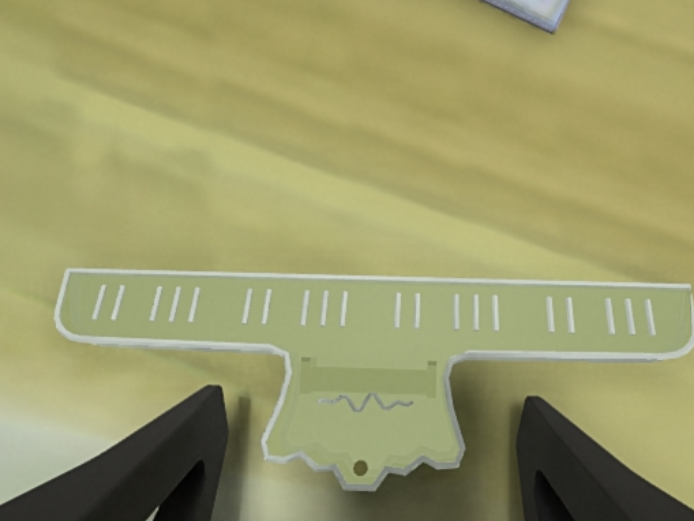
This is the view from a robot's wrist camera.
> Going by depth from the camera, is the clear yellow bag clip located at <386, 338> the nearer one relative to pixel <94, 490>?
No.
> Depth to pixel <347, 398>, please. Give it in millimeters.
Around 115 millimeters.
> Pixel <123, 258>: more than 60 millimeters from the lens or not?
Yes.
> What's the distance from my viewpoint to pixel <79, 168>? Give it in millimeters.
Around 148 millimeters.
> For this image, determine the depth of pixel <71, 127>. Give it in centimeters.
Around 15.0 centimeters.
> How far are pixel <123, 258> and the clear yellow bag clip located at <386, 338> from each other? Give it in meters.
Around 0.069 meters.
